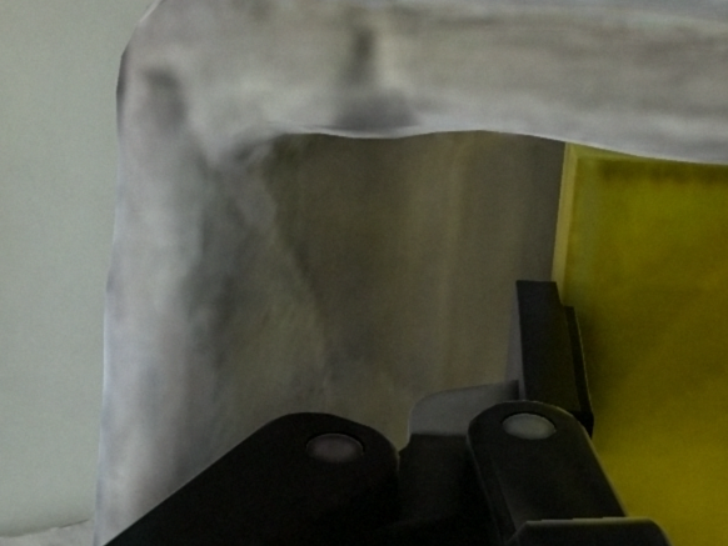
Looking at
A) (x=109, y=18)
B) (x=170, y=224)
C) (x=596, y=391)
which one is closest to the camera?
(x=170, y=224)

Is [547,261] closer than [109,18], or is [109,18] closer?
[547,261]

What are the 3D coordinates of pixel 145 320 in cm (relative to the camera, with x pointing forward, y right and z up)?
(12.5, -2.1, -0.5)

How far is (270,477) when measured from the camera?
0.110 metres

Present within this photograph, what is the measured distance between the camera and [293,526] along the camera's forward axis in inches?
4.12

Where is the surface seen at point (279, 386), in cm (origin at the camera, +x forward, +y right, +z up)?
(14.5, -1.0, -1.3)

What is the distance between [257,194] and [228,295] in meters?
0.011

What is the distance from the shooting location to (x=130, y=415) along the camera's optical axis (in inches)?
5.08

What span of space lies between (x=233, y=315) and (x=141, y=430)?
15 millimetres

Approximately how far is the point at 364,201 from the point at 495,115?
48 mm

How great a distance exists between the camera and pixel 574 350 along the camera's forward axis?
14.1cm

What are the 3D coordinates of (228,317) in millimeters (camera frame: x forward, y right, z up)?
(130, -14, -5)

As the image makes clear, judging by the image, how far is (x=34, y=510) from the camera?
0.272m

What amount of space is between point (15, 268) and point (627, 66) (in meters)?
0.184

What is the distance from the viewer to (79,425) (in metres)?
0.259

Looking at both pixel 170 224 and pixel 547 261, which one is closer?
pixel 170 224

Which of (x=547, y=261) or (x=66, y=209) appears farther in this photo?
(x=66, y=209)

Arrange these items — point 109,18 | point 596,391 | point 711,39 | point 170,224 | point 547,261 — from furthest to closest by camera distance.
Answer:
1. point 109,18
2. point 547,261
3. point 596,391
4. point 170,224
5. point 711,39

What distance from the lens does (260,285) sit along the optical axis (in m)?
0.133

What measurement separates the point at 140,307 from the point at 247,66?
0.097 ft

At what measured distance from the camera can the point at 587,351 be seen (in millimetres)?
154

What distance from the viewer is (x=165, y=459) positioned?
0.431 ft

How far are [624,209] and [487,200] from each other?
0.030 m
